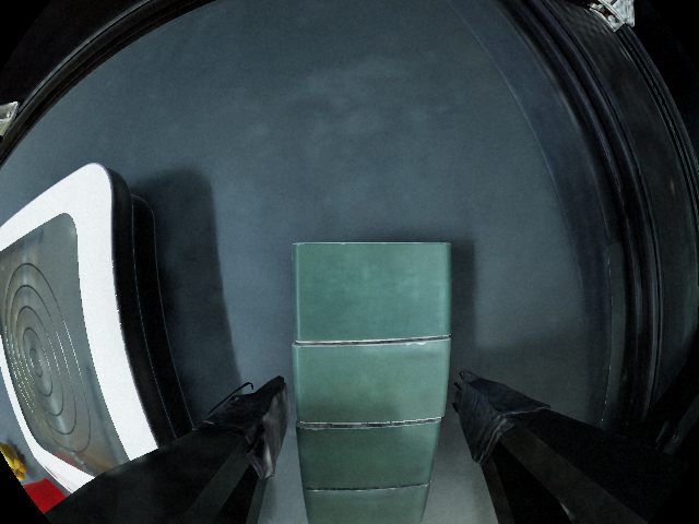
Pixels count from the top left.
real distance point [478, 56] to the green segmented block at [372, 453]: 16.8 cm
sensor-to-point [135, 97] distance: 9.6 cm
the green segmented block at [372, 453] depth value: 5.7 cm
point [235, 319] distance from point [218, 43]: 13.6 cm
camera-to-point [218, 43] distance: 9.7 cm
sensor-to-point [235, 319] distance: 9.4 cm
camera depth of point [617, 242]: 9.8 cm
point [478, 56] depth value: 9.9 cm
